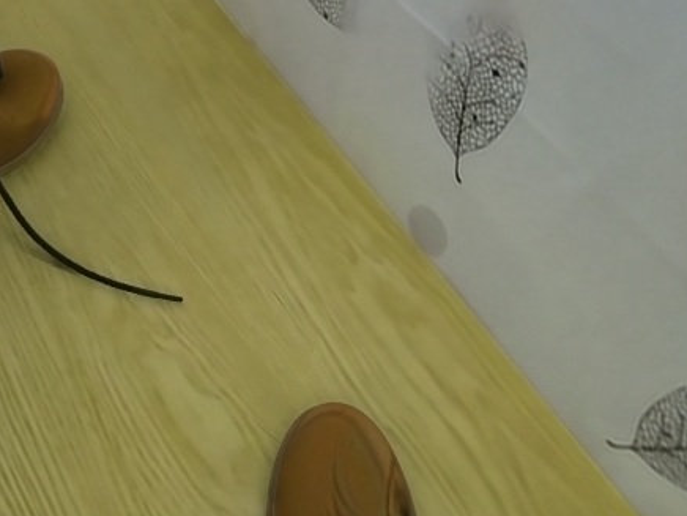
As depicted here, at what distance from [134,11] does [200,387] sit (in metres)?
0.387

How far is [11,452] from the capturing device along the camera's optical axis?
478 mm

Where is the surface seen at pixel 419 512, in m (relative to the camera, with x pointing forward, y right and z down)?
(0.534, 0.049, 0.164)

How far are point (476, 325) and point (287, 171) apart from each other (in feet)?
0.659

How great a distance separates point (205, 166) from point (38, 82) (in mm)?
146

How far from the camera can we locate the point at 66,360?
0.519m

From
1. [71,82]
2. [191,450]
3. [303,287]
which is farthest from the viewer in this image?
[71,82]

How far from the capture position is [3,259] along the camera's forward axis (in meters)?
0.545

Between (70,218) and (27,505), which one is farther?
(70,218)

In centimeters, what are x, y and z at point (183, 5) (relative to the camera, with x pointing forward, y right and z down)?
(75.1, -15.8, -24.8)

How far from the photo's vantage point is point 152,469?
0.497 meters

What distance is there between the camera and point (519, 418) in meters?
0.596

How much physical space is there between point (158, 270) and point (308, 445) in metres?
0.177

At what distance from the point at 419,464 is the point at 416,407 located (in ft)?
0.134

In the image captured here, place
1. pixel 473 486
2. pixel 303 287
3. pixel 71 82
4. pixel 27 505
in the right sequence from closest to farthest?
pixel 27 505 < pixel 473 486 < pixel 303 287 < pixel 71 82

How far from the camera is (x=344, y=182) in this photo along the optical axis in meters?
0.679

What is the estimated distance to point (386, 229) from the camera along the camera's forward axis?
26.08 inches

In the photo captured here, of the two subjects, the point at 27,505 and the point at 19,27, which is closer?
the point at 27,505

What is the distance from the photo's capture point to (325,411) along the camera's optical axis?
50.9cm

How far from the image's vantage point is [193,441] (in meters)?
0.515

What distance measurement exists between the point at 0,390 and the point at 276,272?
0.212m

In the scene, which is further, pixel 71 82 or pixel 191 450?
pixel 71 82

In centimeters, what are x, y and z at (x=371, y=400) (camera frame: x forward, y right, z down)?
(56.9, 1.9, 9.9)
